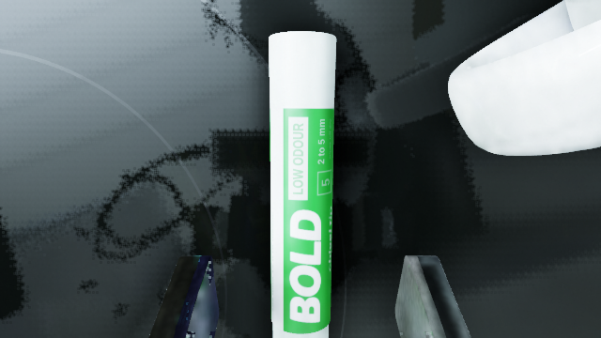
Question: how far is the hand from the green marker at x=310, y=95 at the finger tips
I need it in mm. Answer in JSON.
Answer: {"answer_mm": 46}

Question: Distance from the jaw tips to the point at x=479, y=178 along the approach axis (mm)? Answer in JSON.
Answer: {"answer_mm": 34}

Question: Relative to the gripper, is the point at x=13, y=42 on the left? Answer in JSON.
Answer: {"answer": true}

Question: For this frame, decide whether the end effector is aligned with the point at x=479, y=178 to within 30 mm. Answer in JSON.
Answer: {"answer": false}

